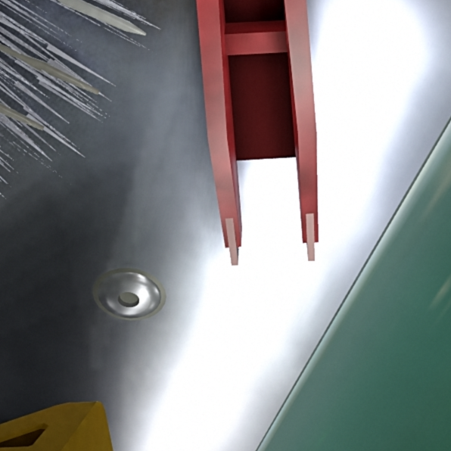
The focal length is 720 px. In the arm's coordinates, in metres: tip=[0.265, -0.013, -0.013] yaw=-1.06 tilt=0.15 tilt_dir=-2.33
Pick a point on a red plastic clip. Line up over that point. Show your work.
Red plastic clip: pixel (273, 13)
Where the gripper would land: (288, 150)
Offset right in the picture ~ -0.002 m
Offset up in the picture ~ 0.030 m
Picture right, in the arm's axes = (cos(yaw), sin(yaw)) = (cos(-1.06), sin(-1.06)) = (0.489, -0.872)
Picture up, in the arm's axes = (-sin(yaw), cos(yaw)) = (0.872, 0.489)
Move = offset right * picture right + offset up * picture up = -0.002 * (0.489, -0.872) + 0.030 * (0.872, 0.489) = (0.025, 0.016) m
Target = tip + move = (0.265, -0.013) + (0.025, 0.016) = (0.290, 0.003) m
Distance to move = sqrt(0.025**2 + 0.016**2) = 0.030 m
Lined up before the move (within 0.02 m)? 0.030 >= 0.02, so no
